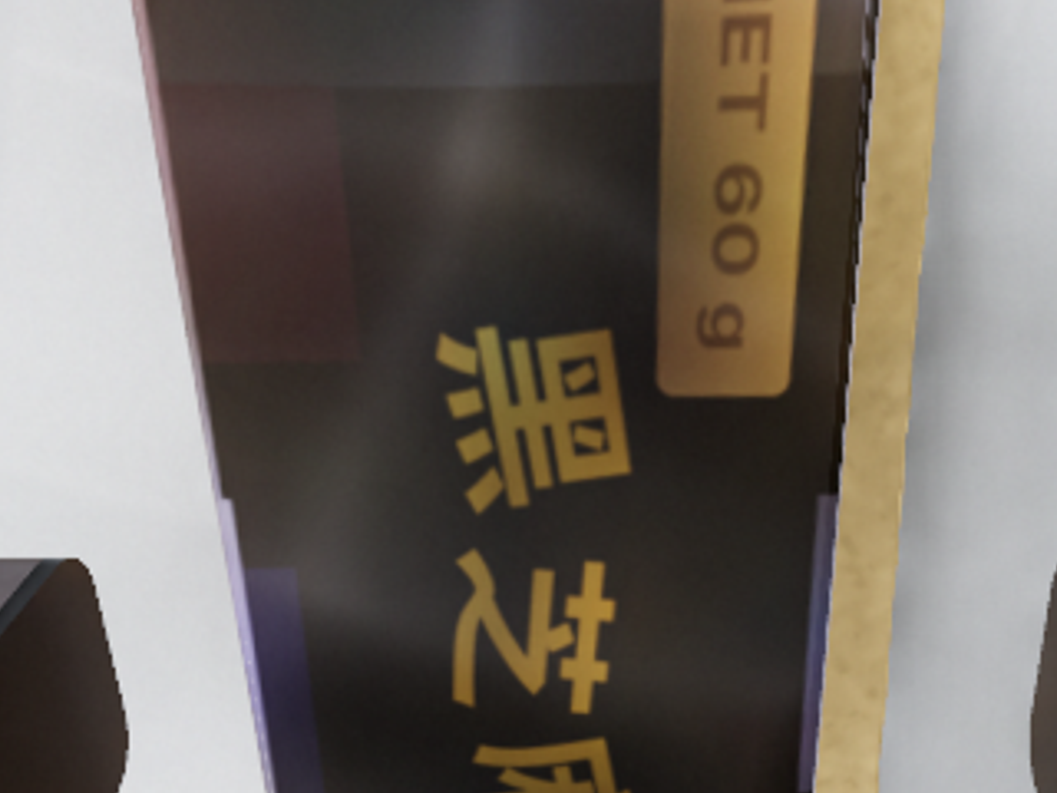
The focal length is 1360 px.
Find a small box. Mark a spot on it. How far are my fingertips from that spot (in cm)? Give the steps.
Where the fingertips would meet: pixel (578, 637), depth ≈ 11.4 cm
Small box: pixel (404, 117), depth ≈ 8.9 cm
Ahead = object depth - fingertip depth = 8.9 - 11.4 = -2.5 cm
Right of the fingertips ≈ -1.0 cm
Down from the fingertips ≈ -3.6 cm
Total distance = sqrt(ahead^2 + right^2 + down^2) = sqrt((-2.5)^2 + (-1.0)^2 + (-3.6)^2) = 4.5 cm
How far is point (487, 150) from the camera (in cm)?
9.0
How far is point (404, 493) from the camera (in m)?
0.103
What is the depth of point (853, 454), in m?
0.140
